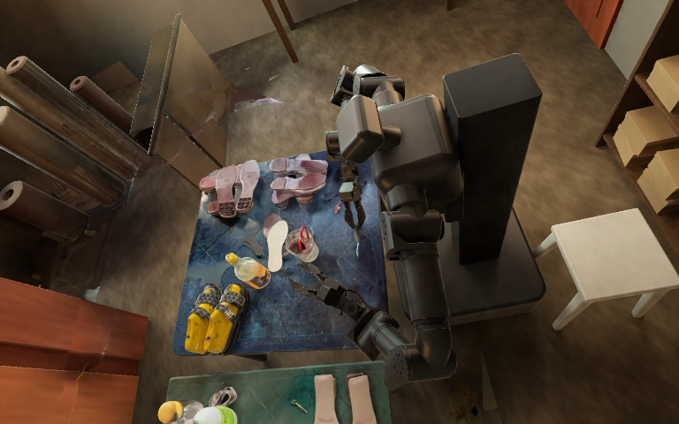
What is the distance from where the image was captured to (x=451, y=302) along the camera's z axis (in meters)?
1.59

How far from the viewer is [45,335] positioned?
68.84 inches

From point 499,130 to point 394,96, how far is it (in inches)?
12.35

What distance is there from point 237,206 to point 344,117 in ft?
2.88

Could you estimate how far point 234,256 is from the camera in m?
1.29

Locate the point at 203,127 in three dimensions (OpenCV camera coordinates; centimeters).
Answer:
(-100.6, -62.6, 265.5)

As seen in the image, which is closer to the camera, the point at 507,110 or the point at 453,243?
the point at 507,110

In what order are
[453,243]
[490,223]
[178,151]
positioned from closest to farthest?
[490,223]
[453,243]
[178,151]

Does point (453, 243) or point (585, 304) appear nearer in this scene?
point (585, 304)

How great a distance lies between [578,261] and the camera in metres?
1.38

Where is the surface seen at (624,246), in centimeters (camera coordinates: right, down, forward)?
(108.3, 13.3, 136.0)

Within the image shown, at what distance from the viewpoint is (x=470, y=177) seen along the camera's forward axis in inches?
39.66

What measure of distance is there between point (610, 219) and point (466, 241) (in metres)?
0.58

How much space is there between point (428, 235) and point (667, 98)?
137.7 cm

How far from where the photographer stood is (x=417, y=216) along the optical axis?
846 millimetres

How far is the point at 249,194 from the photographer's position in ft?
5.37

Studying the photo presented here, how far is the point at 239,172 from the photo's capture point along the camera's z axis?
1728 millimetres
